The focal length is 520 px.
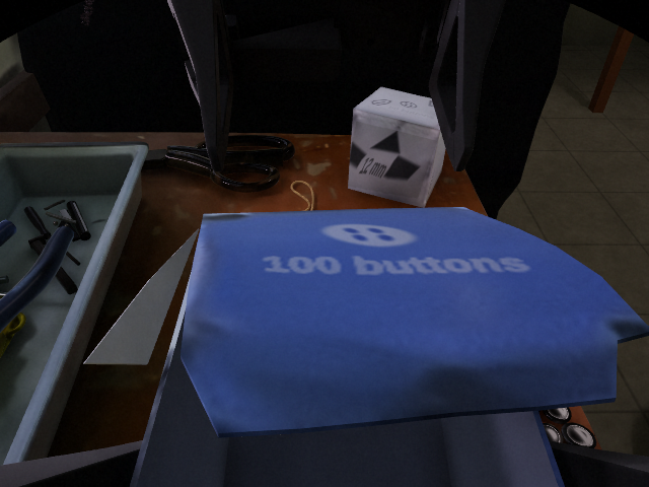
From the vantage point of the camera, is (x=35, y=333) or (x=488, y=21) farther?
(x=35, y=333)

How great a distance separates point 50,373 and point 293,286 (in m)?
0.216

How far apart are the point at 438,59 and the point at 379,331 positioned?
0.617ft

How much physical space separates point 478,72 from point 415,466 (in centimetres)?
13.7

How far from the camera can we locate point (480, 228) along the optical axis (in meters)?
0.116

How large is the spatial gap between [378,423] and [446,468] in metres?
0.097

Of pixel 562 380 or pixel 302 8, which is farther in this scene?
pixel 302 8

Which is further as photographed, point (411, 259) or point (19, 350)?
point (19, 350)

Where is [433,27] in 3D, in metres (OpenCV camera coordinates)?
(0.052, -0.102, 0.246)

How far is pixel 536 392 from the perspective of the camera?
0.242 ft

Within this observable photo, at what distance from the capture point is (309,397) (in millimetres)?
71

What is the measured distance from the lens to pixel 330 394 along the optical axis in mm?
71

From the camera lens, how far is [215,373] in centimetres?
7.1

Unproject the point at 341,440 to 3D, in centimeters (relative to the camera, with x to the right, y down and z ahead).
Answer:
(0.5, 6.0, 15.8)

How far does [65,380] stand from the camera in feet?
0.938

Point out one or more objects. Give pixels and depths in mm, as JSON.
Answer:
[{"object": "black handled scissors", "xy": [241, 161], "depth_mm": 477}, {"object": "white cardboard box", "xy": [388, 150], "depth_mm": 425}, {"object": "blue handled pliers", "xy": [42, 269], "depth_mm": 321}]

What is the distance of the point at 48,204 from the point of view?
0.432 m

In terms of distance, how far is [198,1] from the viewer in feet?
0.623
